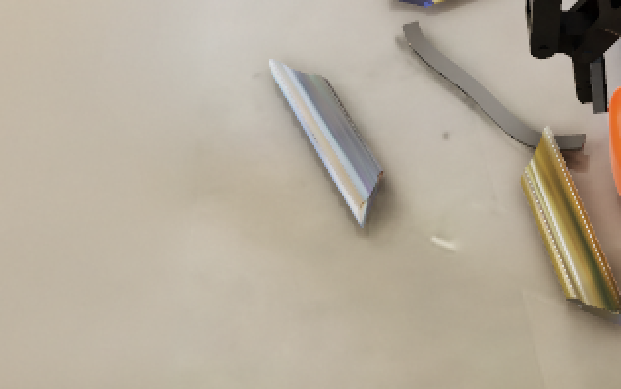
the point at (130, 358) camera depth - 747 mm
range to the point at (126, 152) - 825 mm
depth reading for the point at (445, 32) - 836 mm
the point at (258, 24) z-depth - 864 mm
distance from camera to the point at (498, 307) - 726 mm
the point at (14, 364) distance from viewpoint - 757 mm
